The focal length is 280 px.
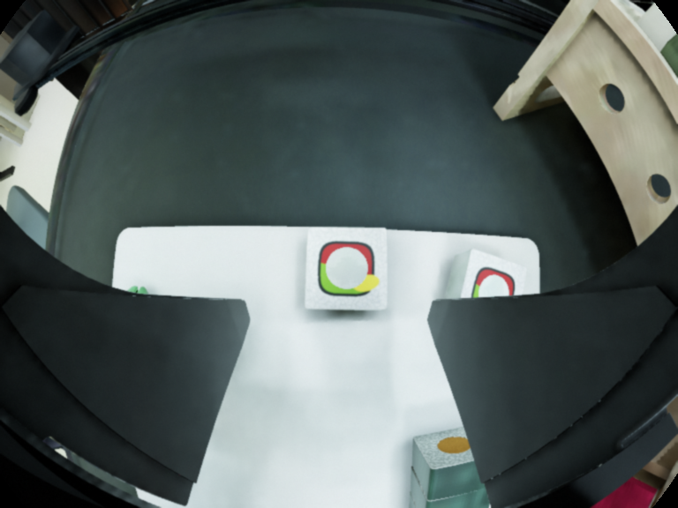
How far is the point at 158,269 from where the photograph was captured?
0.469 ft

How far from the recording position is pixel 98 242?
15.4 centimetres

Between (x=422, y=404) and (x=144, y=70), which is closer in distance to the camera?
(x=422, y=404)

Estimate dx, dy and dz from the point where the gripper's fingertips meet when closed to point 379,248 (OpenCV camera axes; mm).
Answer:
(18, -25, 16)

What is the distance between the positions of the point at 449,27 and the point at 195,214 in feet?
0.869

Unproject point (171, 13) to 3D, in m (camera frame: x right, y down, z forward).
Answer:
(-0.184, -0.264, 0.183)

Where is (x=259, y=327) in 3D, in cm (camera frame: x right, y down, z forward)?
(-4.2, 3.9, 13.9)

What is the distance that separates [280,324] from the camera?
139 millimetres

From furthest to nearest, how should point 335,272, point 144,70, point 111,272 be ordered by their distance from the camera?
point 144,70 > point 111,272 > point 335,272

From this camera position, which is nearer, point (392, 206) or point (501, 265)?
point (501, 265)

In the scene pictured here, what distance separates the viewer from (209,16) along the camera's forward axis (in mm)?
187

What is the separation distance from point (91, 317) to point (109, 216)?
0.608 feet

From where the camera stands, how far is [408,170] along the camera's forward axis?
0.160 m

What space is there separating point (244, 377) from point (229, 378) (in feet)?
0.188

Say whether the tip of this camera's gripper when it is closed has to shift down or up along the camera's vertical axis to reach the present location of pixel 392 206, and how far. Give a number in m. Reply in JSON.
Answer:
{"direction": "up", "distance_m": 0.050}

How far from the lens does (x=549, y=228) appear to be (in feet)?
0.510

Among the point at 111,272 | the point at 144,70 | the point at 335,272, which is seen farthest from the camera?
the point at 144,70

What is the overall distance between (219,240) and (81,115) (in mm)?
242

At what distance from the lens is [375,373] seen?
13.6cm

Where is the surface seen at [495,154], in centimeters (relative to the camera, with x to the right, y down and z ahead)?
(10.8, -6.8, 16.2)

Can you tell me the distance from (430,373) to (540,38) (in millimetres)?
364

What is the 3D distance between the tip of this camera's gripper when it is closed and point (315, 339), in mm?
39

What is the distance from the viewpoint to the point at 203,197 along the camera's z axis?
158 millimetres

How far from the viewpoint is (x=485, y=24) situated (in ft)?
0.612

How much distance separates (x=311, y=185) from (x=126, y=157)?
15.3 cm

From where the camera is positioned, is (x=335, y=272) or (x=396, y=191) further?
(x=396, y=191)

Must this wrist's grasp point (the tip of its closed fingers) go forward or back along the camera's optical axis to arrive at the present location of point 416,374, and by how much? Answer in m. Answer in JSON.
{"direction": "forward", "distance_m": 0.028}
